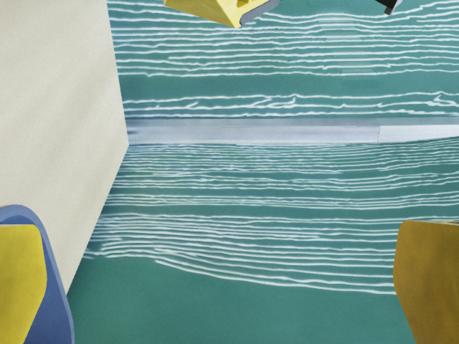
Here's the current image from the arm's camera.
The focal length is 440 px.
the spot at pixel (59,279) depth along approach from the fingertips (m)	0.171
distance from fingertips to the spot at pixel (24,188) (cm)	34.0
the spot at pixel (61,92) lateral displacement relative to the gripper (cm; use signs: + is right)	-17.6
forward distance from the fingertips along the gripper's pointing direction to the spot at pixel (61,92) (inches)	15.3
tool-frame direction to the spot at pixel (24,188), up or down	down
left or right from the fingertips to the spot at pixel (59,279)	left
